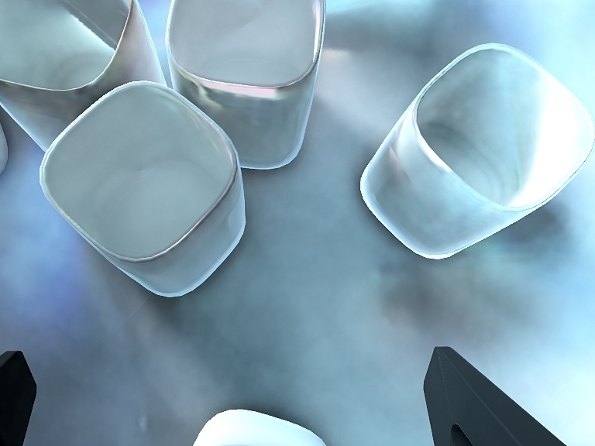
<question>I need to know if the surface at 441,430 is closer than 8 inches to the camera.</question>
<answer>Yes</answer>
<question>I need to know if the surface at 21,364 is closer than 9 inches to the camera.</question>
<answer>Yes</answer>
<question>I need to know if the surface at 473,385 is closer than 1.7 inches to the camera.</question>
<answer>No</answer>
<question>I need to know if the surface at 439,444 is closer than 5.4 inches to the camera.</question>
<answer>Yes</answer>
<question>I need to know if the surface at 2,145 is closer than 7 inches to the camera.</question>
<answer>No</answer>
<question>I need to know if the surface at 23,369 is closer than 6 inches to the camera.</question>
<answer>Yes</answer>
